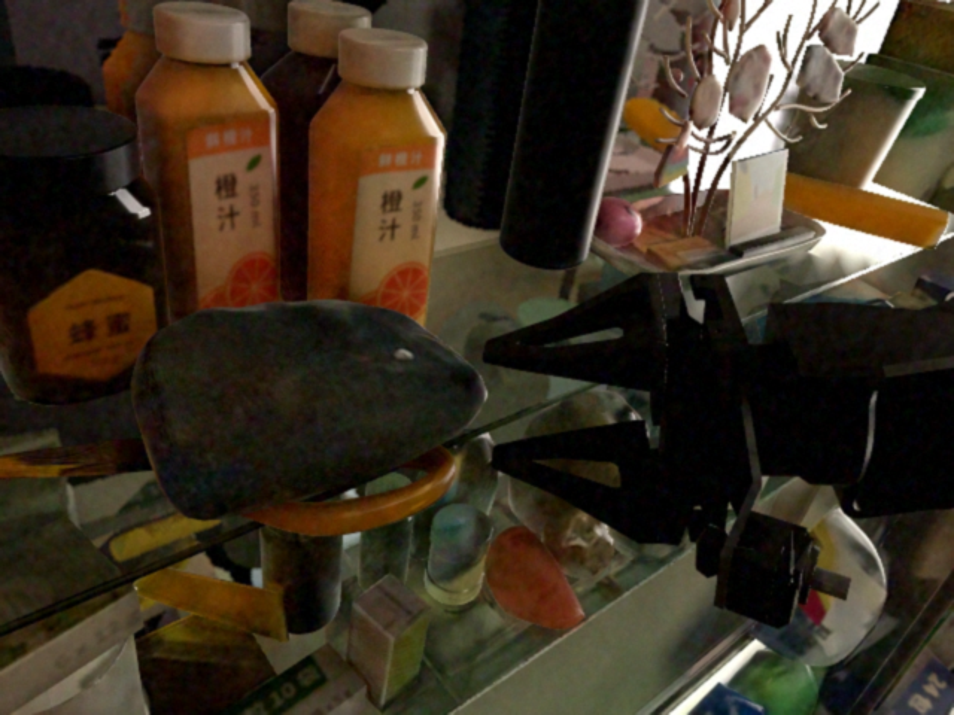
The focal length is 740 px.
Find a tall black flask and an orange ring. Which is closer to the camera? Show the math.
Tall black flask: at (565, 35), depth ≈ 44.0 cm
Orange ring: at (306, 513), depth ≈ 29.3 cm
Comparison: 29.3 < 44.0
Closer to the camera: orange ring
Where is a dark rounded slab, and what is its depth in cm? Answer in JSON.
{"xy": [248, 428], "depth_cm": 28.6}
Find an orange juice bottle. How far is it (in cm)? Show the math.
Location: (361, 212)
Endpoints: (308, 194), (438, 209)
Size in pixels = √((438 - 308)² + (209 - 194)²) = 131 px
Real size ≈ 6.5 cm
Depth = focal length × real size / size in pixels = 740 × 6.5 / 131 = 36.7 cm
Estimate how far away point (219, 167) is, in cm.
34.6
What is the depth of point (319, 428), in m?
0.29
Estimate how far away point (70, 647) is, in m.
0.39
